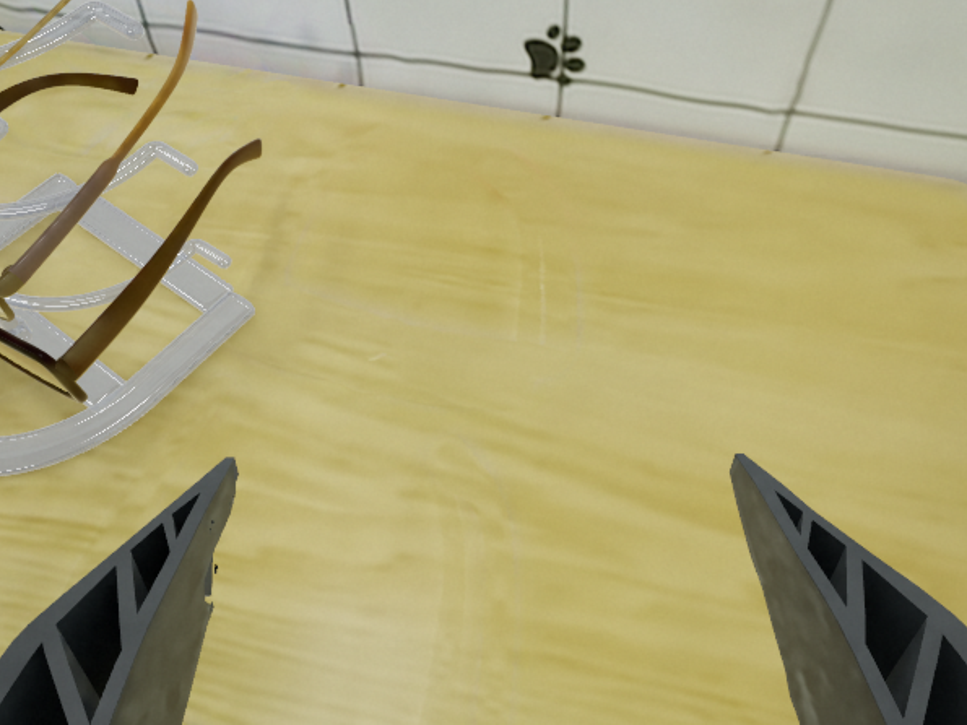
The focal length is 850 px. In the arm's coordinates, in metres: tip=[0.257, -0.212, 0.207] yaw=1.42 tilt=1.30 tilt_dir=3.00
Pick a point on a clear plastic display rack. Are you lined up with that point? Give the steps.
Clear plastic display rack: at (112, 416)
Going straight down, the gripper lands at: (477, 701)
Error right in the picture ≈ -0.155 m
Error up in the picture ≈ 0.112 m
Picture right, in the arm's axes = (cos(yaw), sin(yaw)) = (cos(1.42), sin(1.42)) = (0.150, 0.989)
Picture up, in the arm's axes = (-sin(yaw), cos(yaw)) = (-0.989, 0.150)
Move = error right × picture right + error up × picture up = -0.155 × (0.150, 0.989) + 0.112 × (-0.989, 0.150) = (-0.134, -0.136) m
New position = tip + move = (0.257, -0.212) + (-0.134, -0.136) = (0.123, -0.348) m
Length of the move = √((-0.134)² + (-0.136)²) = 0.191 m
Lined up (within 0.02 m)? 0.191 ≥ 0.02, so no
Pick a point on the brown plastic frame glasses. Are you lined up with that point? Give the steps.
Brown plastic frame glasses: at (90, 342)
Going straight down, the gripper lands at: (477, 701)
Error right in the picture ≈ -0.145 m
Error up in the picture ≈ 0.115 m
Picture right, in the arm's axes = (cos(yaw), sin(yaw)) = (cos(1.42), sin(1.42)) = (0.150, 0.989)
Picture up, in the arm's axes = (-sin(yaw), cos(yaw)) = (-0.989, 0.150)
Move = error right × picture right + error up × picture up = -0.145 × (0.150, 0.989) + 0.115 × (-0.989, 0.150) = (-0.135, -0.126) m
New position = tip + move = (0.257, -0.212) + (-0.135, -0.126) = (0.122, -0.338) m
Length of the move = √((-0.135)² + (-0.126)²) = 0.185 m
Lined up (within 0.02 m)? 0.185 ≥ 0.02, so no
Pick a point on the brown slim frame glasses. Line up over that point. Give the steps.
Brown slim frame glasses: at (13, 280)
Going straight down, the gripper lands at: (477, 701)
Error right in the picture ≈ -0.150 m
Error up in the picture ≈ 0.108 m
Picture right, in the arm's axes = (cos(yaw), sin(yaw)) = (cos(1.42), sin(1.42)) = (0.150, 0.989)
Picture up, in the arm's axes = (-sin(yaw), cos(yaw)) = (-0.989, 0.150)
Move = error right × picture right + error up × picture up = -0.150 × (0.150, 0.989) + 0.108 × (-0.989, 0.150) = (-0.129, -0.132) m
New position = tip + move = (0.257, -0.212) + (-0.129, -0.132) = (0.128, -0.344) m
Length of the move = √((-0.129)² + (-0.132)²) = 0.185 m
Lined up to begin with (within 0.02 m)? 0.185 ≥ 0.02, so no
